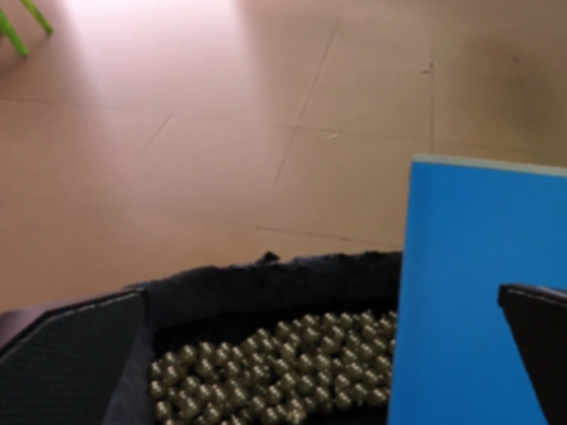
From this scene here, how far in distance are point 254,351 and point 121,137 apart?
1154 millimetres

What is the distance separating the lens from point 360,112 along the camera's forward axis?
5.185 feet

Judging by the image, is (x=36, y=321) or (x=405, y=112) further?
(x=405, y=112)

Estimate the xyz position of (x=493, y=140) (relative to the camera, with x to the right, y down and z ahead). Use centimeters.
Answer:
(78.6, -26.9, 138.2)

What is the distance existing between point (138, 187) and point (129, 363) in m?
0.82

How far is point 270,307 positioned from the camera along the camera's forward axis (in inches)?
32.51

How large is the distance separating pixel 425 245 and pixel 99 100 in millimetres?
1869

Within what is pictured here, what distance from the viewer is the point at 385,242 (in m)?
1.12

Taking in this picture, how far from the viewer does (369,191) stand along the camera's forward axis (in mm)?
1271

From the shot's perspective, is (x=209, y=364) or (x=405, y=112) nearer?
(x=209, y=364)

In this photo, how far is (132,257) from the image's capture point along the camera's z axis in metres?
1.19

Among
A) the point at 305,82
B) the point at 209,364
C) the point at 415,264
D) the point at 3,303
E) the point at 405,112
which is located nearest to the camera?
the point at 415,264

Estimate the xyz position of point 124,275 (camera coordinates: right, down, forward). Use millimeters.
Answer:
(-429, 175, 1152)

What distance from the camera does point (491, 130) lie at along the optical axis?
1.42 m

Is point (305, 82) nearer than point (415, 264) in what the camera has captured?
No

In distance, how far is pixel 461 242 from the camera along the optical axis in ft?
0.69

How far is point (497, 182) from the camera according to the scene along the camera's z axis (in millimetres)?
237

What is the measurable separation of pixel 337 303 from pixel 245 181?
66.8cm

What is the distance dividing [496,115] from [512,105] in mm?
114

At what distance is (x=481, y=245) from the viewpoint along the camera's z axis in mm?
206

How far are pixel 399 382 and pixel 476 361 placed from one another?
3.7 cm

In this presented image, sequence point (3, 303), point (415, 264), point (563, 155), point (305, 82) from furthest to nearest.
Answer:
point (305, 82) → point (563, 155) → point (3, 303) → point (415, 264)

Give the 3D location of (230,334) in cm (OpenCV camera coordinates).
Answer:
(-10.2, 24.9, 81.1)
